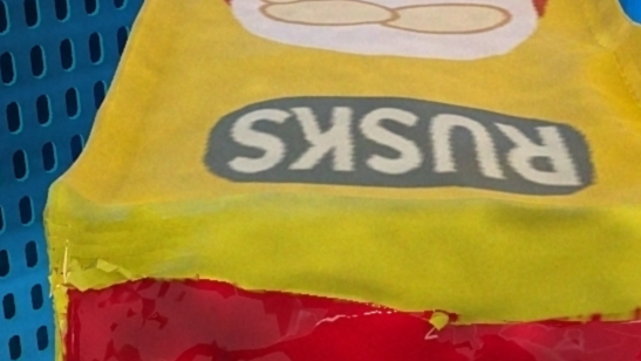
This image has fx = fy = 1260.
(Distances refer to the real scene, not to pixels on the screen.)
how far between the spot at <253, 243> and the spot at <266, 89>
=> approximately 41mm
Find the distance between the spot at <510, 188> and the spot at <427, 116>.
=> approximately 19mm
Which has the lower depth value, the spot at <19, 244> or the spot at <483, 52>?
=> the spot at <483, 52>
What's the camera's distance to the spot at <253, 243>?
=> approximately 99mm
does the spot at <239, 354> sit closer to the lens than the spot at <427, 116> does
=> yes
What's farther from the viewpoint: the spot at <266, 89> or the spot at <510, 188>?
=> the spot at <266, 89>
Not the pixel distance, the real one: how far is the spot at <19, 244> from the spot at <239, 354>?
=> approximately 219mm
